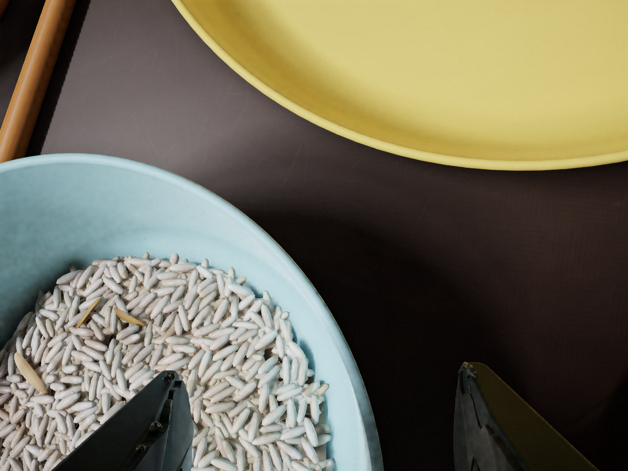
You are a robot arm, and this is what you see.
**need distance the food scraps at column 181, row 330 to the spot at pixel column 143, row 112
Answer in centimeters.**
5.8 centimetres.

**Figure out whether the wooden chopstick at column 12, row 140 or the spot at pixel column 532, row 71 is nearer the camera.**
The spot at pixel column 532, row 71.

**Estimate depth: the food scraps at column 181, row 330. Answer in centimeters.**
15.3 centimetres.

**In terms of distance from the camera, does the spot at pixel column 610, row 34 exceed the spot at pixel column 143, row 112? True or false?**
False.

**how far away is the spot at pixel column 319, row 44 from the camera in this shot
Answer in centimeters.**
15.8 centimetres.

